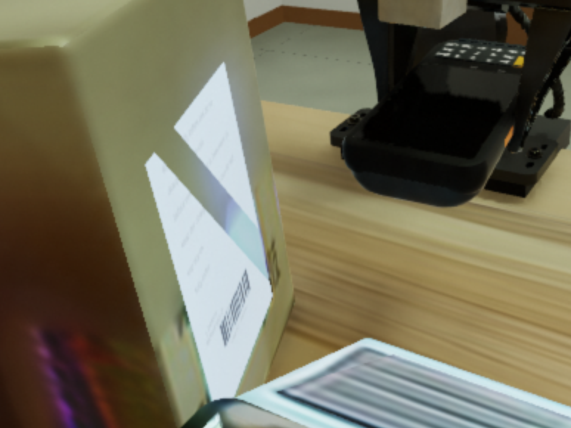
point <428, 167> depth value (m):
0.335
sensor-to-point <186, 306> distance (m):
0.326
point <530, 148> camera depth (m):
0.600
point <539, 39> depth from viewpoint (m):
0.342
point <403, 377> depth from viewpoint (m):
0.346
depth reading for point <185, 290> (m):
0.325
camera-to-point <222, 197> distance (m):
0.367
